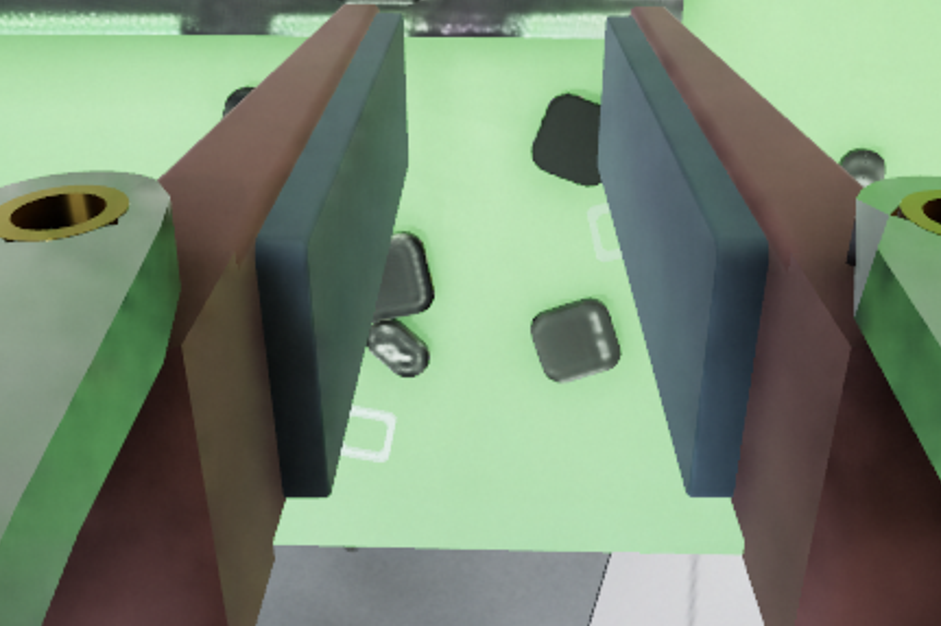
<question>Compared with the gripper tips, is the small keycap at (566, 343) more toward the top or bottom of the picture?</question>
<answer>The small keycap at (566, 343) is closer to the bottom edge than the gripper tips.</answer>
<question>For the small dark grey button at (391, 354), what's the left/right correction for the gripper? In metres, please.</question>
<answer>0.022 m to the left to line up with the small dark grey button at (391, 354).</answer>
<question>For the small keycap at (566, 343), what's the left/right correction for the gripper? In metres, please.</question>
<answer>0.012 m to the right to line up with the small keycap at (566, 343).</answer>
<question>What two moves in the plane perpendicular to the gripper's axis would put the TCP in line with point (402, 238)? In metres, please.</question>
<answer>To line the gripper up with point (402, 238) in its own frame, it should move 0.019 m to the left and 0.043 m down.</answer>
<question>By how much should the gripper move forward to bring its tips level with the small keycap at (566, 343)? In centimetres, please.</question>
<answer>4.3 cm from the fingertips.</answer>
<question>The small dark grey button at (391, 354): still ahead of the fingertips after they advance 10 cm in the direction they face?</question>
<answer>no</answer>
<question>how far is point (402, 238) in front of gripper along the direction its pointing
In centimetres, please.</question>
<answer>4.6 cm more.</answer>
